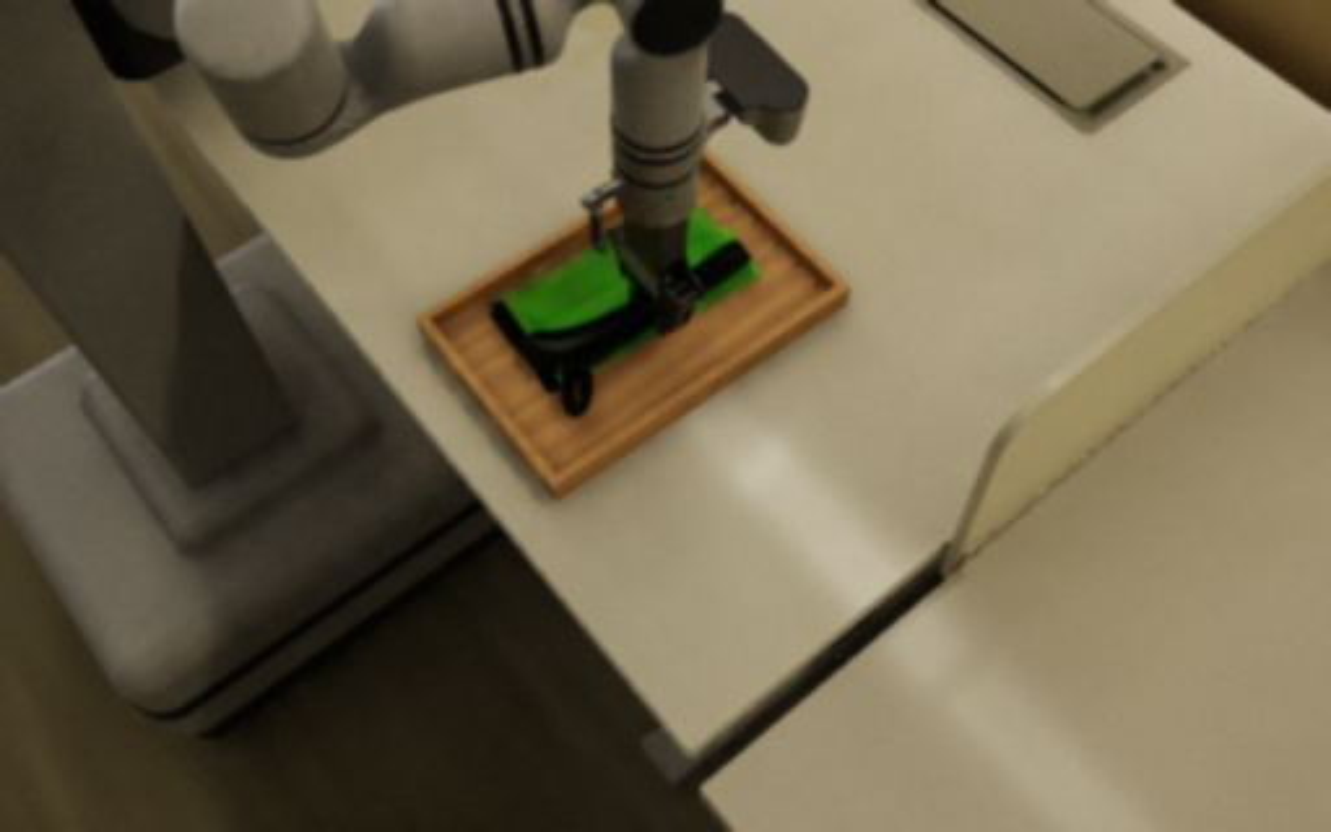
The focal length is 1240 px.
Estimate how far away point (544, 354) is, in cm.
96.5
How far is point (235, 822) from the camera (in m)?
1.632
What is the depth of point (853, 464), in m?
0.941
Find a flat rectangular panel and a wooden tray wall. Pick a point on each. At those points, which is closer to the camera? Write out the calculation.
Flat rectangular panel: at (1142, 81), depth ≈ 116.8 cm
Wooden tray wall: at (612, 445), depth ≈ 92.4 cm
Compare the depths: 92.4 < 116.8
Answer: wooden tray wall
